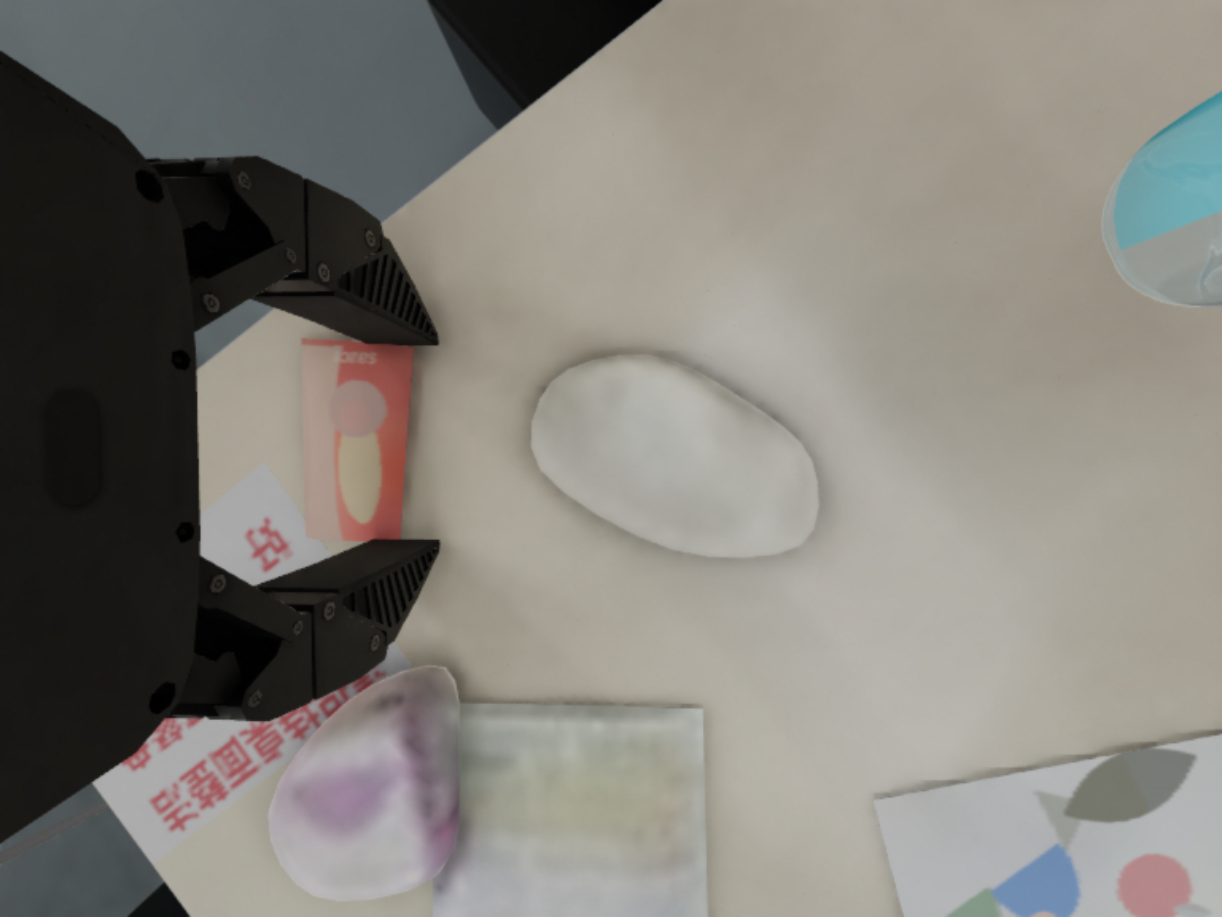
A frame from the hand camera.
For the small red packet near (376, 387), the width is 4.1 cm.
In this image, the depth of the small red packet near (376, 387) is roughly 18.7 cm.
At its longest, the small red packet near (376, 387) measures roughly 7.8 cm.
